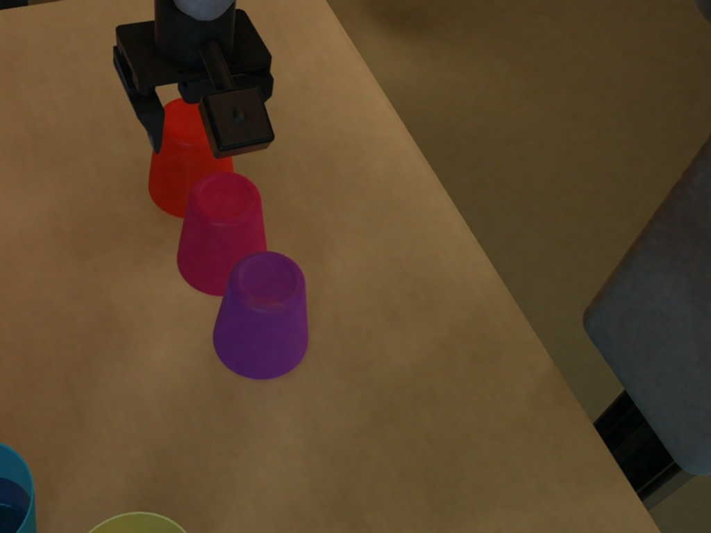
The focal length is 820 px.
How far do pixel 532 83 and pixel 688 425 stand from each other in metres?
1.538

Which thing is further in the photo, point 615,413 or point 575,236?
point 575,236

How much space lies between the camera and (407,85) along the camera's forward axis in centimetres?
197.0

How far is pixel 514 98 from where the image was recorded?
6.573ft

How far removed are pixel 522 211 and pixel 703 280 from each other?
123.2 cm

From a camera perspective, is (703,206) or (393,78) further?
(393,78)

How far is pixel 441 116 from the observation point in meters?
1.928

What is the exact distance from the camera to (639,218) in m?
1.835

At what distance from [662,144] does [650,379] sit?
1.479 meters

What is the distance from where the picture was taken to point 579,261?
5.700 ft

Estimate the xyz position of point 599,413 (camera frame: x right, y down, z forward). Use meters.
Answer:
(0.455, 0.274, 1.533)

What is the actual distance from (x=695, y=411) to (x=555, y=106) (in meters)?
1.494

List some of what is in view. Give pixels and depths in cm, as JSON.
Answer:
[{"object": "pink plastic cup", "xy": [214, 225], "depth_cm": 62.4}, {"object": "purple plastic cup", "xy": [248, 334], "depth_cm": 60.6}]

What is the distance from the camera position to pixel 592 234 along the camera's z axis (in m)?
1.786

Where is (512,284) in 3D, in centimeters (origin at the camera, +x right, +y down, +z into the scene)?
(32.0, 3.7, 167.5)

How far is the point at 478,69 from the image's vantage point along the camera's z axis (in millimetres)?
2044

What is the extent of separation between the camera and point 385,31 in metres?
2.074
